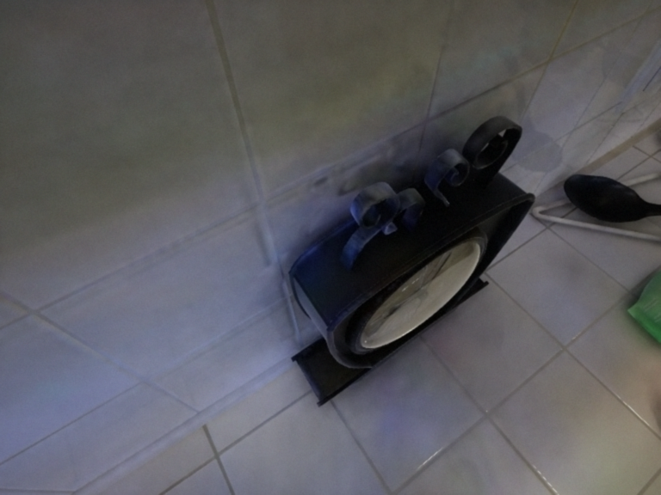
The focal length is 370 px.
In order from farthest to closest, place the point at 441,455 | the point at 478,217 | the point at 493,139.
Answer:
the point at 441,455
the point at 478,217
the point at 493,139

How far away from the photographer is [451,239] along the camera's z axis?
0.22 metres

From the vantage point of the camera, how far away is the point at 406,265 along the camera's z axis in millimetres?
216

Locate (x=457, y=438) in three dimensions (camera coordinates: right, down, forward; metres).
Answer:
(0.114, 0.172, 0.335)

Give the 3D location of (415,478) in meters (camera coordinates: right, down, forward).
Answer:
(0.073, 0.198, 0.319)

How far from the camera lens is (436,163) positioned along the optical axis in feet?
0.68

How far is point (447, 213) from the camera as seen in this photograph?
0.777 feet

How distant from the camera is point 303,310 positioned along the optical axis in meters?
0.28

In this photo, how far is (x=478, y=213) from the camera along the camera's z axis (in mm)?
237

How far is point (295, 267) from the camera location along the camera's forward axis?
0.23m

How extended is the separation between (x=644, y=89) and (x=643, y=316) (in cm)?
24.1

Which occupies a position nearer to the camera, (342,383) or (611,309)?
(342,383)

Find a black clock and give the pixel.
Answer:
(355,265)

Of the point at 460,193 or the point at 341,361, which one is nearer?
the point at 460,193

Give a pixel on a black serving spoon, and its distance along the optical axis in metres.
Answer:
(620, 205), 0.466 metres

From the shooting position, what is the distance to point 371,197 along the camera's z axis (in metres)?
0.18

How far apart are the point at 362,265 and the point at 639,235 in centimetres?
41.7

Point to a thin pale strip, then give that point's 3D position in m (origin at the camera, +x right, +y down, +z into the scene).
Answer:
(630,234), at (0.360, -0.016, 0.448)

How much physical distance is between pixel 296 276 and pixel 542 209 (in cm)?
38.1

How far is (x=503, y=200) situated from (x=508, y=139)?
4.1 centimetres
